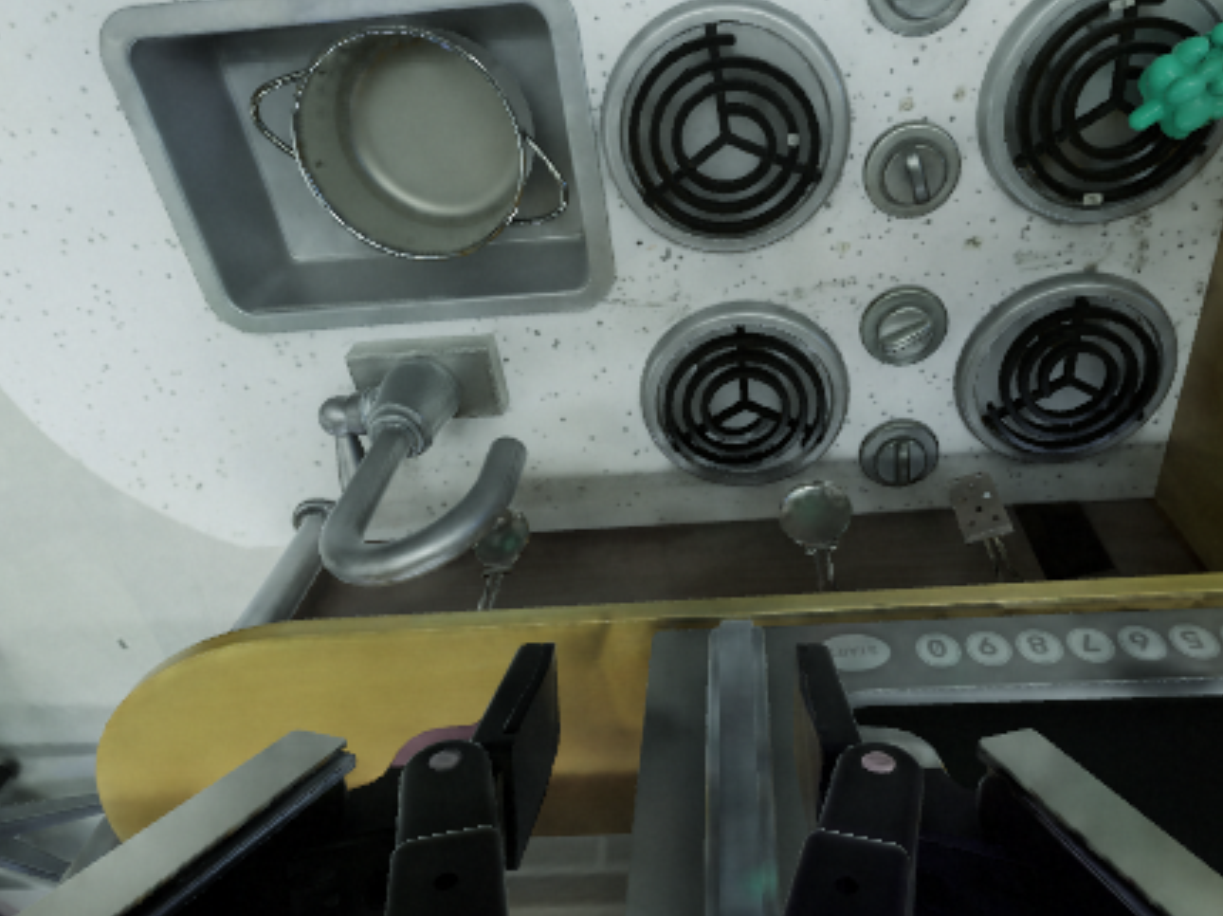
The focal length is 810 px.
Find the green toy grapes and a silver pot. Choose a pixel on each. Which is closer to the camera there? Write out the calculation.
Green toy grapes: at (1221, 64), depth ~ 37.0 cm
Silver pot: at (416, 186), depth ~ 52.5 cm
Comparison: 37.0 < 52.5
Closer to the camera: green toy grapes
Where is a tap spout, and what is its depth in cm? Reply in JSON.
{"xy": [368, 564], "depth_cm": 35.2}
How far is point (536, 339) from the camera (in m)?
0.51
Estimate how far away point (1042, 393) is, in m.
0.51
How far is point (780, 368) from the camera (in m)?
0.50
